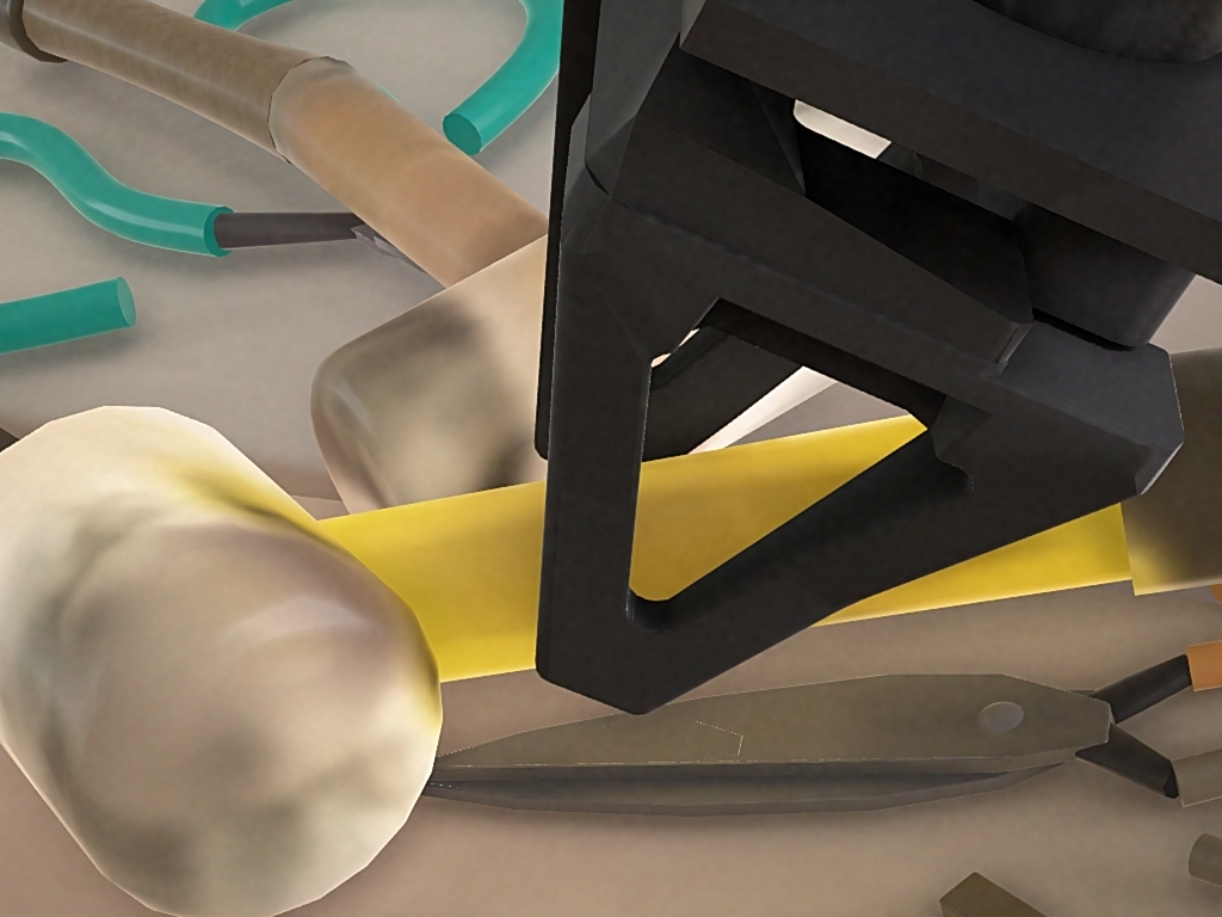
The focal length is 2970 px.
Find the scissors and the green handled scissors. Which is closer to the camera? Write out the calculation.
Scissors: at (833, 745), depth: about 35.3 cm
Green handled scissors: at (197, 223), depth: about 50.5 cm
Comparison: 35.3 < 50.5
Closer: scissors
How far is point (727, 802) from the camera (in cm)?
35.3
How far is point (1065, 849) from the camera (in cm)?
33.7
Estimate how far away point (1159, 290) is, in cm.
30.2
